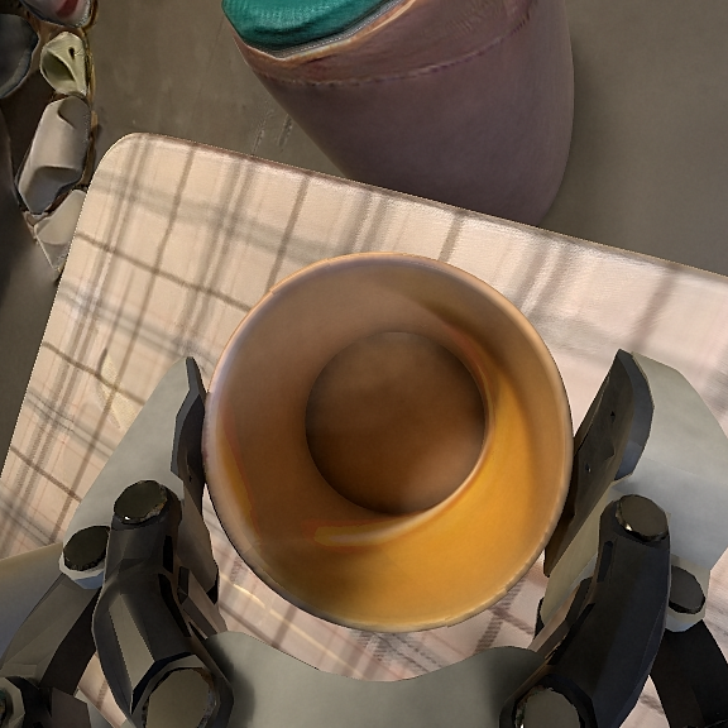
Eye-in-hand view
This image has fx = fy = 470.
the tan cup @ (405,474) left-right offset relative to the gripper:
Right: 0.3cm.
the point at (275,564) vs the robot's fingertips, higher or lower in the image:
Lower.
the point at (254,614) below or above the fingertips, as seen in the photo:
Below.
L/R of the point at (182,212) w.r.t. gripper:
Left.
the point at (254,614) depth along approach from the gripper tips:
0.8cm.
